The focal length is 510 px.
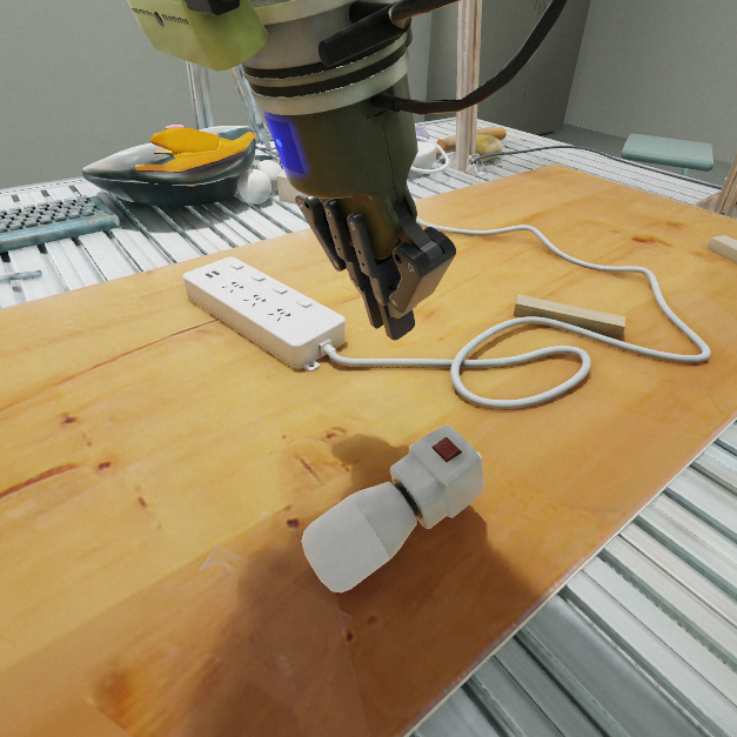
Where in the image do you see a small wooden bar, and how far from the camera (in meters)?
[582, 320], 0.567 meters

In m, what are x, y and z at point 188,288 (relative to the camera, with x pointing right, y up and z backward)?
(-0.212, 0.095, -0.606)

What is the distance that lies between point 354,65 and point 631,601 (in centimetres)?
35.6

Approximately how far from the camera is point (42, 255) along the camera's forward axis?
0.739 metres

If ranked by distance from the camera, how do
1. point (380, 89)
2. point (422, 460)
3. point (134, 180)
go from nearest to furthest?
point (380, 89), point (422, 460), point (134, 180)

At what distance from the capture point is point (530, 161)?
1.111 m

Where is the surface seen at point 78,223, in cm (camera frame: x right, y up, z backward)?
(-42.6, 21.4, -75.4)

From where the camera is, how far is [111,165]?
0.757m

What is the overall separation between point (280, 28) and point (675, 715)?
0.397 metres

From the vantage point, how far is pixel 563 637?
31.9cm

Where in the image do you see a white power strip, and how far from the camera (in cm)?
(309, 336), 51.0 cm

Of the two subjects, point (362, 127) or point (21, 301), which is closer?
point (362, 127)

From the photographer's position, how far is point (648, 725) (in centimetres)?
28.3

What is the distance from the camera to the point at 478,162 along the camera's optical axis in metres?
1.028

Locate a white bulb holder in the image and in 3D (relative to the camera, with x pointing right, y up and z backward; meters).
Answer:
[440,484], at (0.046, -0.074, -0.328)

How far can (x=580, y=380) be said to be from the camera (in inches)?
19.50

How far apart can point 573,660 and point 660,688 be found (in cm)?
5.5

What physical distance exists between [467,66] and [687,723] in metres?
0.986

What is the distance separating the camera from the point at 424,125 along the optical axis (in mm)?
1349

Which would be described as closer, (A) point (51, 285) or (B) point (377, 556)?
(B) point (377, 556)
